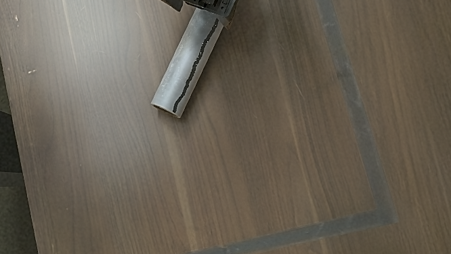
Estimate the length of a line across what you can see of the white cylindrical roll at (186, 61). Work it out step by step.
True size ≈ 4.5 cm
Edges: (173, 55), (203, 69)
Apparent size = √((203 − 173)² + (69 − 55)²) = 33 px
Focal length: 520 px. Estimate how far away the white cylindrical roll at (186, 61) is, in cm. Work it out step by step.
Distance = focal length × true size ÷ apparent size = 520 × 4.5 ÷ 33 = 70.9 cm
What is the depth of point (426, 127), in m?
0.713
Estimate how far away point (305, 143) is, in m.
0.726
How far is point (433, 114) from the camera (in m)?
0.714
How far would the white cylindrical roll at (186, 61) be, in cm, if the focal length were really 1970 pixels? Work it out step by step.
Distance = focal length × true size ÷ apparent size = 1970 × 4.5 ÷ 33 = 268.6 cm
